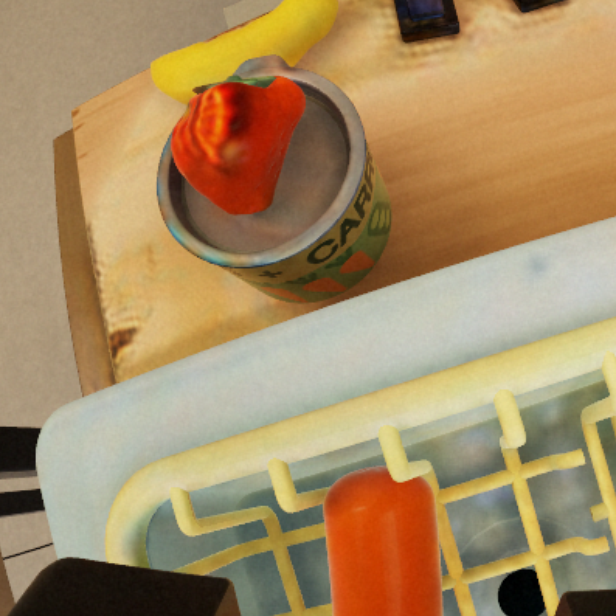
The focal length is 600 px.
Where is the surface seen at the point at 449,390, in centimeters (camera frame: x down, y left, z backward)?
(1.6, -2.8, -11.4)

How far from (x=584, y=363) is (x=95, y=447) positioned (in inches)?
4.59

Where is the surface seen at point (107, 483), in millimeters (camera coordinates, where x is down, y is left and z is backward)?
(43, 51, -141)

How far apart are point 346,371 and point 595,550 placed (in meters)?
0.08

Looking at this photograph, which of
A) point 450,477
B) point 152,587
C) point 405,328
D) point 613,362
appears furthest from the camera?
point 450,477

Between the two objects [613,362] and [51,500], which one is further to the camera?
[51,500]

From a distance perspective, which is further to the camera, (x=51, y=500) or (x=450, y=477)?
(x=450, y=477)

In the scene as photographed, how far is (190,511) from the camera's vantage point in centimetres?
12.6

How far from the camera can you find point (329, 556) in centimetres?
13.4

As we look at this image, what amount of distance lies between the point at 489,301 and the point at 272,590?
117mm

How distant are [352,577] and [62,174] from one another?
0.820 feet

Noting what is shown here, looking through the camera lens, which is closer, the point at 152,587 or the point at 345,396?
the point at 152,587

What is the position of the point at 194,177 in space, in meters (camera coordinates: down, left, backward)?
(-0.035, 0.031, -0.158)

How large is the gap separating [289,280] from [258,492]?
0.07 metres

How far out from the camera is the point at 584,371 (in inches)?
4.30

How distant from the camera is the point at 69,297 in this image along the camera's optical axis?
27.2 centimetres

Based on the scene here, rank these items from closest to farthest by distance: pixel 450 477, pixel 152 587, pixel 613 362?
pixel 152 587
pixel 613 362
pixel 450 477

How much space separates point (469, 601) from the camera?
15.1 cm

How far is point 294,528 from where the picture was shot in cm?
17.8

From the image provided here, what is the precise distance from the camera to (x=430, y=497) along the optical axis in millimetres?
132

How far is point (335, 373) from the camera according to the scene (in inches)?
5.10

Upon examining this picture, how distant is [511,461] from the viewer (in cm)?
15.5

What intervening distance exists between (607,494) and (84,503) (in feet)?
0.44
